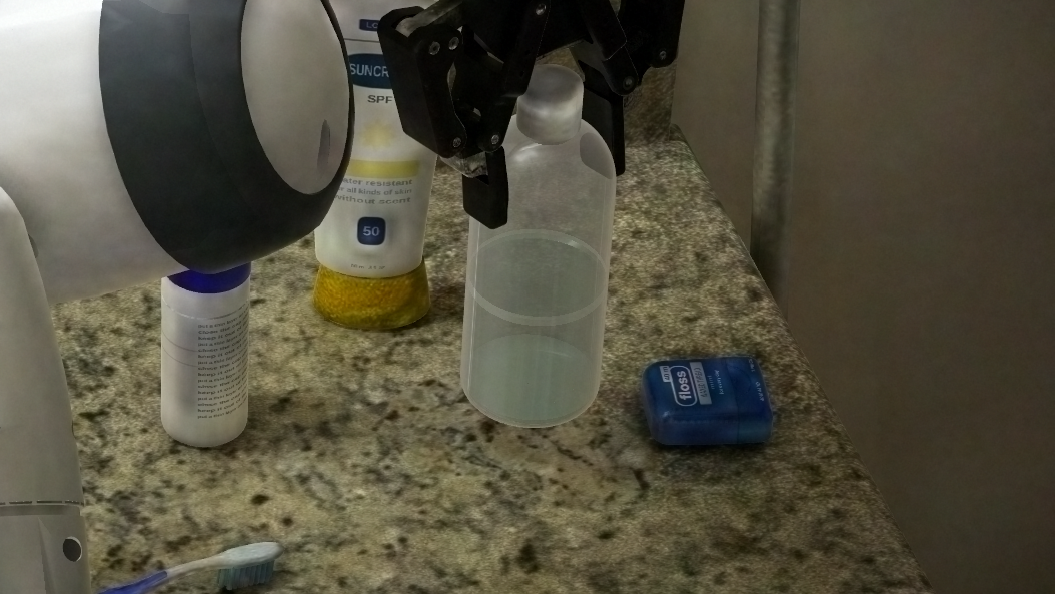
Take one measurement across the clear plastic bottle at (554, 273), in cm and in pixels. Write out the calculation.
True span ≈ 5.8 cm
Edges: (467, 266), (608, 278)
Apparent span = √((608 - 467)² + (278 - 266)²) = 142 px
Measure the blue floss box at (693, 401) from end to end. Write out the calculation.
True span ≈ 5.3 cm
Edges: (642, 404), (768, 397)
Apparent span = √((768 - 642)² + (404 - 397)²) = 126 px
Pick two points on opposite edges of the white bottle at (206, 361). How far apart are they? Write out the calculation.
True span ≈ 3.6 cm
Edges: (161, 361), (249, 361)
Apparent span = 249 - 161 = 88 px
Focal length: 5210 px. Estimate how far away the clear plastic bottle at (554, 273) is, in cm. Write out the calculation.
Distance from the camera = focal length × true span / apparent span = 5210 × 5.8 / 142 = 212.8 cm
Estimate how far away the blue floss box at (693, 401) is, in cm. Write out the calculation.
Distance from the camera = focal length × true span / apparent span = 5210 × 5.3 / 126 = 219.2 cm
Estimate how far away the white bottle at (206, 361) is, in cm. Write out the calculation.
Distance from the camera = focal length × true span / apparent span = 5210 × 3.6 / 88 = 213.1 cm
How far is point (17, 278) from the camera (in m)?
1.479
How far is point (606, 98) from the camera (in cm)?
211.0
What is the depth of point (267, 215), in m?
1.520
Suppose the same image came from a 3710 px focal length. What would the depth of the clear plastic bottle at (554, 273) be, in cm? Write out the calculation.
Distance from the camera = focal length × true span / apparent span = 3710 × 5.8 / 142 = 151.5 cm
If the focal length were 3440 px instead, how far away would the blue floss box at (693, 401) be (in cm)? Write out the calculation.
Distance from the camera = focal length × true span / apparent span = 3440 × 5.3 / 126 = 144.7 cm
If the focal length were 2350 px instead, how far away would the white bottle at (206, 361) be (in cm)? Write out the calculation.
Distance from the camera = focal length × true span / apparent span = 2350 × 3.6 / 88 = 96.1 cm
